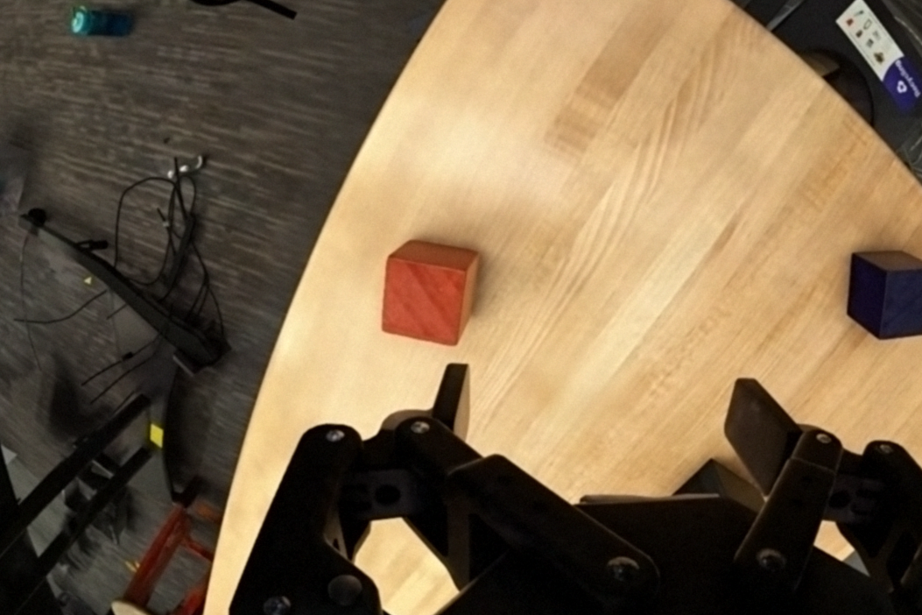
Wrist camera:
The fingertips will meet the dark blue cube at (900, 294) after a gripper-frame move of 23cm to the right, 0cm up and 11cm forward.
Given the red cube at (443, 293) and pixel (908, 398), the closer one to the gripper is the red cube at (443, 293).
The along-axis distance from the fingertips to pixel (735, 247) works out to 17cm.
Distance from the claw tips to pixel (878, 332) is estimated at 25cm.
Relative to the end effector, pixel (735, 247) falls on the right.
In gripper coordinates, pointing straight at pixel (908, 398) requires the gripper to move down.
